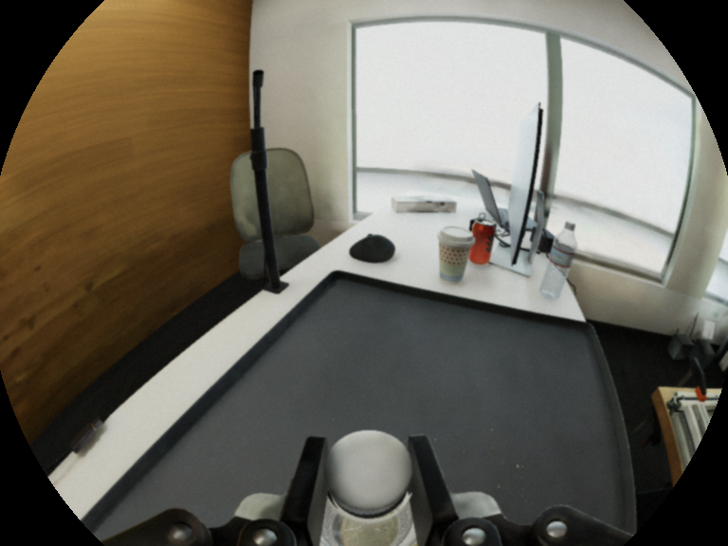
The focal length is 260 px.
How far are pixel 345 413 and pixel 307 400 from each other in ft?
0.188

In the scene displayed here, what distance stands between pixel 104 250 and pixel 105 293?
265 mm

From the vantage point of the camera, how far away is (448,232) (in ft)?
1.852

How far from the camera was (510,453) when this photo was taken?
235 mm

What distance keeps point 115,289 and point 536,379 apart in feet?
6.587

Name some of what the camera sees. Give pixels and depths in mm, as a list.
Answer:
- black computer mouse (368, 248): 693 mm
- monitor (503, 261): 703 mm
- water bottle (565, 238): 459 mm
- open laptop (502, 217): 1101 mm
- paper cup (451, 275): 587 mm

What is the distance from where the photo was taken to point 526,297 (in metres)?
0.547

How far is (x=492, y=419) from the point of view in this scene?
0.936ft

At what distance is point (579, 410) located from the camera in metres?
0.262

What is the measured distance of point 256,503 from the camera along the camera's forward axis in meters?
0.043

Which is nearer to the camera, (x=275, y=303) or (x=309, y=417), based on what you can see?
(x=309, y=417)

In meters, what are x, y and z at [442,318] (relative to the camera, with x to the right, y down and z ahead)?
(0.153, 0.088, 0.488)

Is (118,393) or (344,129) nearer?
(118,393)

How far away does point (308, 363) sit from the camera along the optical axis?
1.274 ft

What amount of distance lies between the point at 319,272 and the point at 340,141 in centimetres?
142.7

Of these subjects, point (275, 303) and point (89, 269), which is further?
point (89, 269)

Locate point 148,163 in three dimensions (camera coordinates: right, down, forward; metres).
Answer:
(-1.397, -0.709, 1.165)

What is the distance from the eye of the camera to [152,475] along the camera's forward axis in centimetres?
17.8
